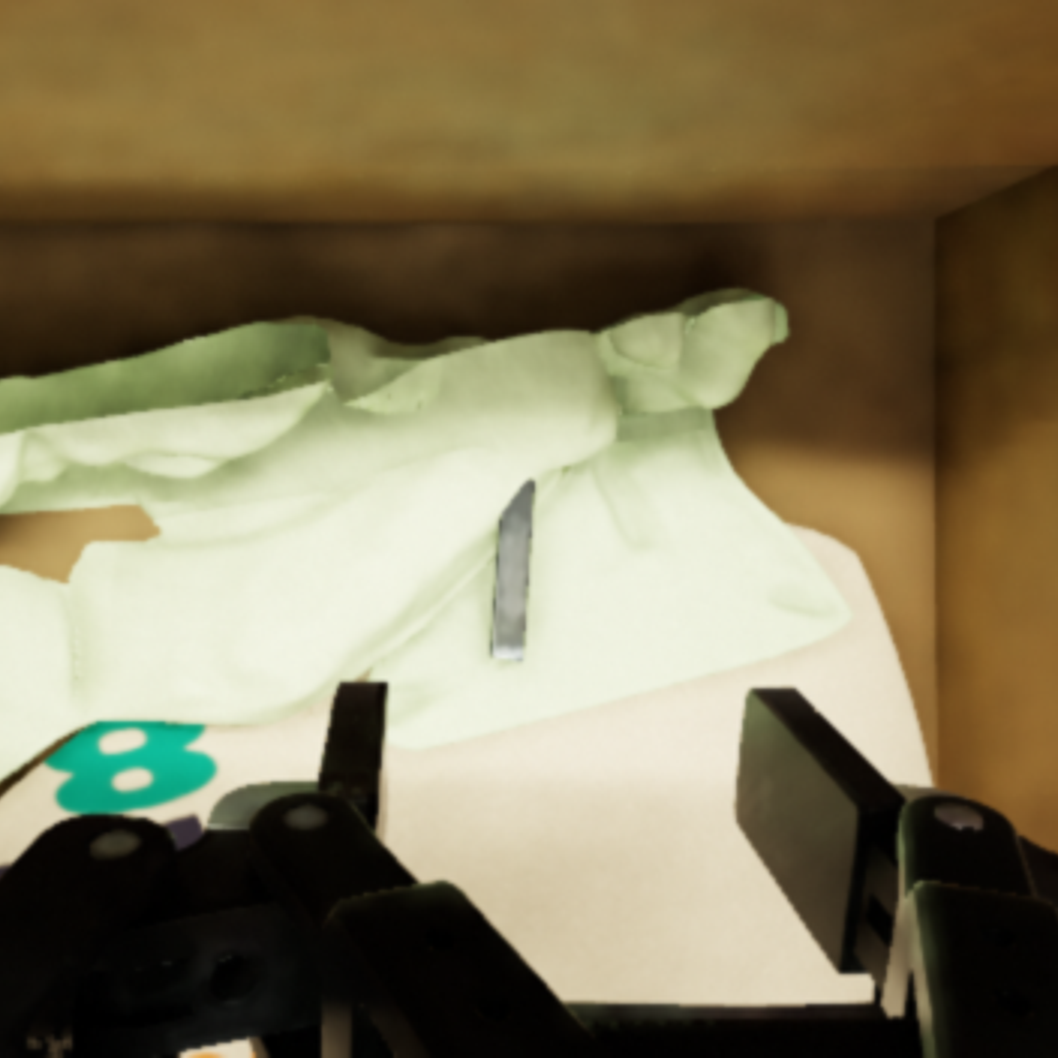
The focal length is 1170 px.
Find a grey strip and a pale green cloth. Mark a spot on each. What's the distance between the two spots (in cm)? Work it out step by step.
Grey strip: at (518, 545), depth ≈ 31.2 cm
Pale green cloth: at (359, 491), depth ≈ 31.6 cm
Gap in the image plane ≈ 4.5 cm
Depth gap = 31.6 - 31.2 = 0.4 cm
Distance = √(gap in the image plane² + depth gap²) = √(4.5² + 0.4²) = 4.5 cm
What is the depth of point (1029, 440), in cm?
30.5
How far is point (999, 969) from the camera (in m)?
0.092
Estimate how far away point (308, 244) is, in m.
0.339
